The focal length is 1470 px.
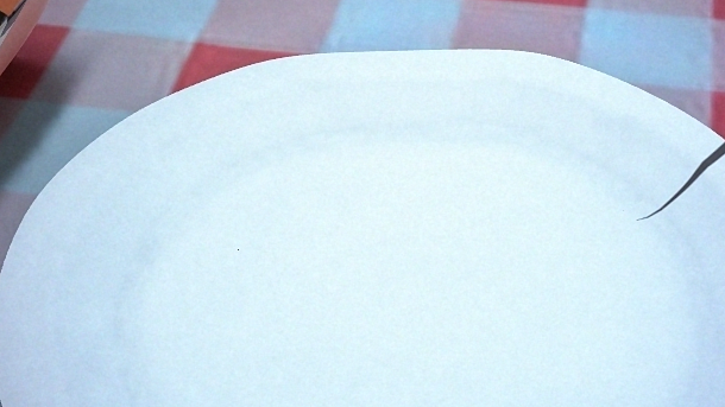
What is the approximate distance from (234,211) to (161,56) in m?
0.082

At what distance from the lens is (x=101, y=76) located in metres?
0.449

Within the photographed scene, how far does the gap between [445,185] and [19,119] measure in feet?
0.418

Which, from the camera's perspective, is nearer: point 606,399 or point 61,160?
point 606,399

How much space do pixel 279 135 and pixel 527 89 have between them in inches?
2.86

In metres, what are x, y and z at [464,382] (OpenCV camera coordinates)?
(0.024, 0.042, 0.346)

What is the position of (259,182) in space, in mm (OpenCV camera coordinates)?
(-28, -6, 406)

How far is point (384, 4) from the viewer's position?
0.480 meters

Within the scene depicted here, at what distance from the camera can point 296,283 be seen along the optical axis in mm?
374

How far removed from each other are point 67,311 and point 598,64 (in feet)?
0.610

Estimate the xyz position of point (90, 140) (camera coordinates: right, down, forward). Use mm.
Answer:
(-78, -18, 424)

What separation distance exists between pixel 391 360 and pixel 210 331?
0.148ft

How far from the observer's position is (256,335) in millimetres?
359

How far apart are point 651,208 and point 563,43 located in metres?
0.086

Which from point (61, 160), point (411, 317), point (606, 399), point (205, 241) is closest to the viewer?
point (606, 399)

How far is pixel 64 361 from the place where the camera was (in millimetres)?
341

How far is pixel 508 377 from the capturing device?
0.347 metres

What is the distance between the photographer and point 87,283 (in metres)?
0.366

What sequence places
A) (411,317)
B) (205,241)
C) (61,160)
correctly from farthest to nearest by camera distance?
(61,160) > (205,241) > (411,317)

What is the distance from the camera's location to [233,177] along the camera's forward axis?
16.04 inches

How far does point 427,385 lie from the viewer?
0.346 metres

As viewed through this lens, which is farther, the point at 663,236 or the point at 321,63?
the point at 321,63

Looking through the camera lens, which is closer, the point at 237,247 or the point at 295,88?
the point at 237,247
